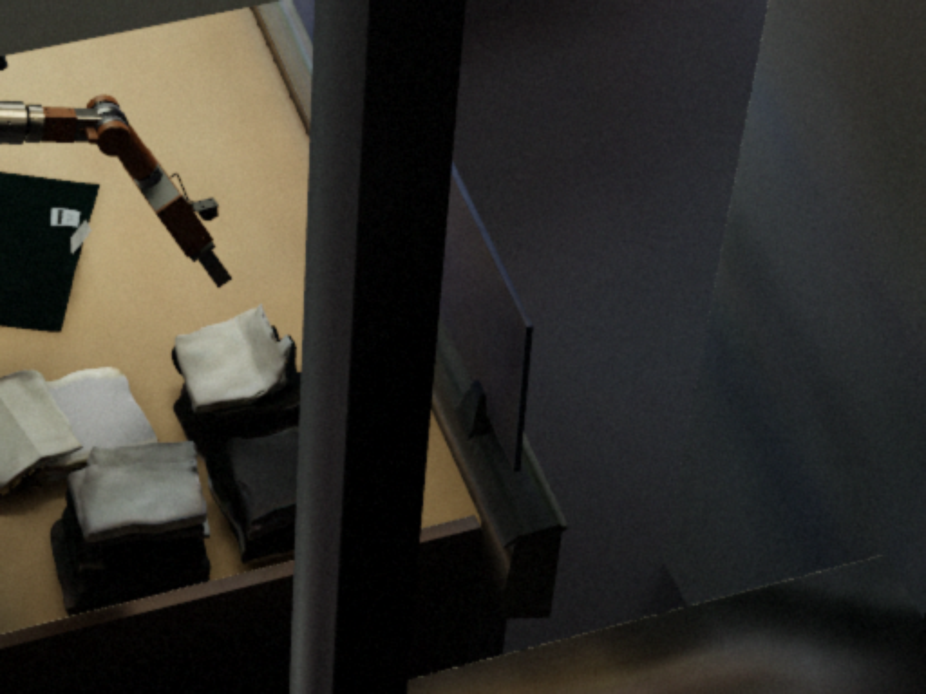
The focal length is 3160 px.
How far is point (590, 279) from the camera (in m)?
5.727
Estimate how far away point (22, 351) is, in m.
4.553
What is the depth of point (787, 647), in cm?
429.1
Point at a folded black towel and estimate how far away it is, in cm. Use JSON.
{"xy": [261, 412], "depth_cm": 441.9}
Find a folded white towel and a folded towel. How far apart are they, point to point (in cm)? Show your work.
Folded white towel: pixel (237, 360), depth ≈ 446.4 cm
Folded towel: pixel (98, 420), depth ≈ 443.5 cm
Offset in the image plane ≈ 21.1 cm
Depth offset = 446.4 − 443.5 = 2.9 cm
Straight-line distance = √(offset in the image plane² + depth offset²) = √(21.1² + 2.9²) = 21.3 cm
